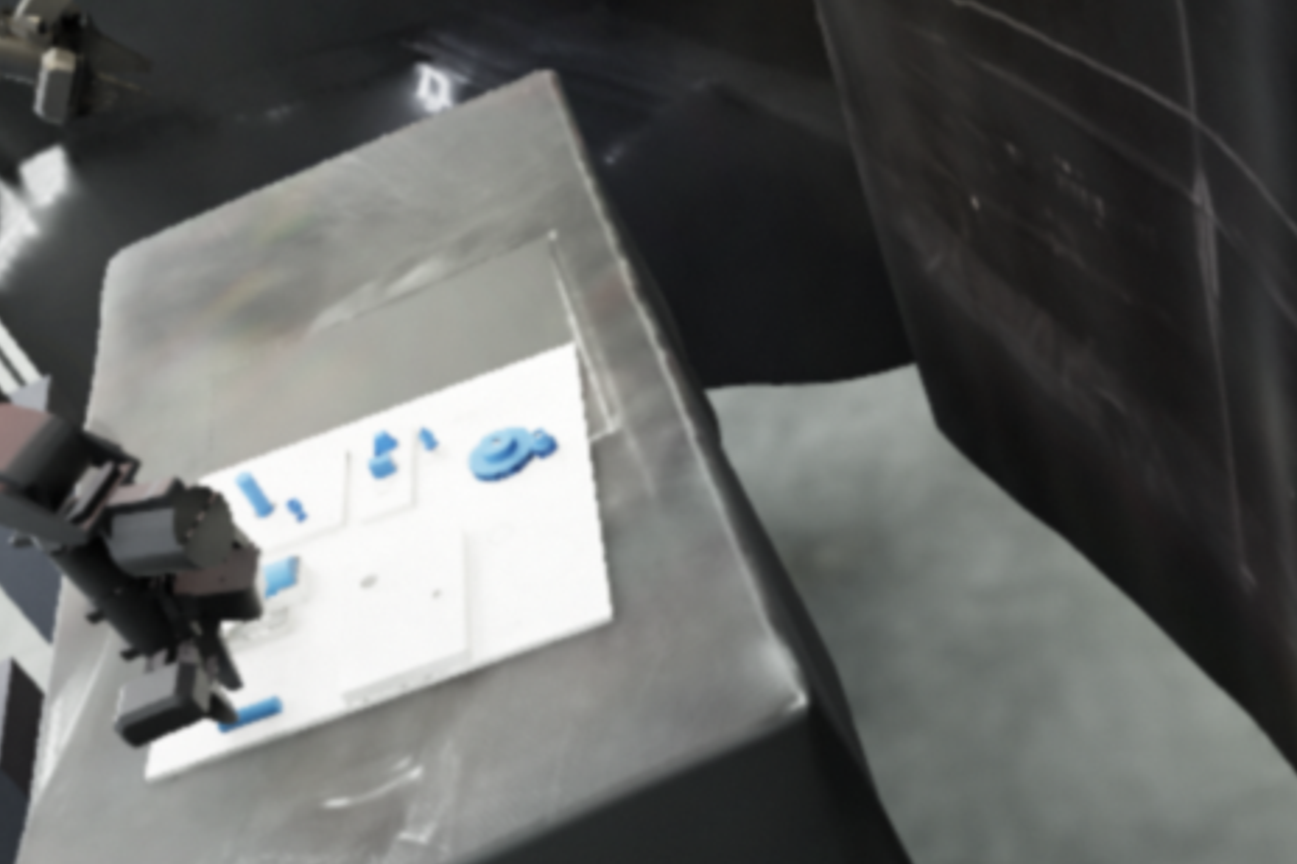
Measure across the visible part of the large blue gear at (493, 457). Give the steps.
Physical span ≈ 5.9 cm
Endpoints: (469, 470), (531, 439)
Span in pixels = sqrt((531 - 469)^2 + (470 - 439)^2) = 69 px
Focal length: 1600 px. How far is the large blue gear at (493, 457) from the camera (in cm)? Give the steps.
Distance = focal length * physical span / span in pixels = 1600 * 5.9 / 69 = 136.8 cm
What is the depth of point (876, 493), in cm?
236.9
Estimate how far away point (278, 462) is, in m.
1.510
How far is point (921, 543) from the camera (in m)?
2.259
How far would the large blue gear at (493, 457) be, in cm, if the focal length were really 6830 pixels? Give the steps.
Distance = focal length * physical span / span in pixels = 6830 * 5.9 / 69 = 584.0 cm
